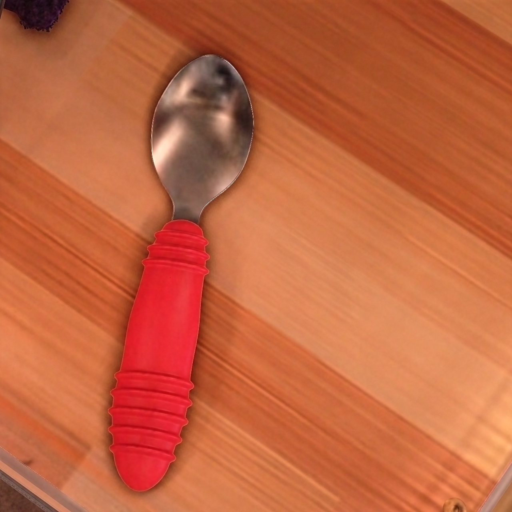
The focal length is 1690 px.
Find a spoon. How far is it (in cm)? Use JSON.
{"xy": [149, 390], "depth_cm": 48.5}
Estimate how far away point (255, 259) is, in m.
0.51
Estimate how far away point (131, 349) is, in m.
0.49
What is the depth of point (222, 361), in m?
0.50
